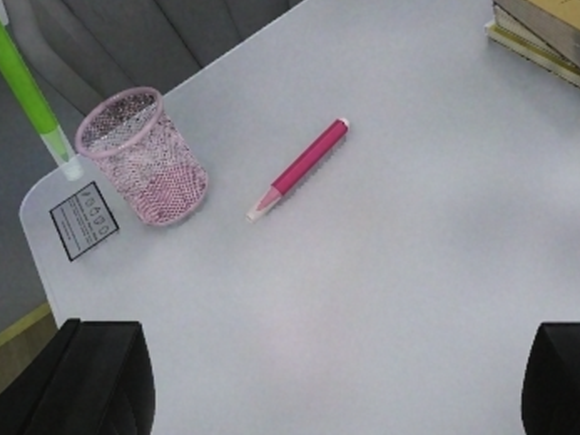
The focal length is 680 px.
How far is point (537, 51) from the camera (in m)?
0.577
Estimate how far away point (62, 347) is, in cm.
10.3
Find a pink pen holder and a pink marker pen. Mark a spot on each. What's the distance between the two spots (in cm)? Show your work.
Pink pen holder: pixel (171, 204), depth ≈ 65.4 cm
Pink marker pen: pixel (303, 168), depth ≈ 60.5 cm
Difference in the image plane ≈ 12.9 cm
Depth difference = 65.4 - 60.5 = 4.9 cm
Total distance = √(difference in the image plane² + depth difference²) = √(12.9² + 4.9²) = 13.8 cm
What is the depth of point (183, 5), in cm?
113.3
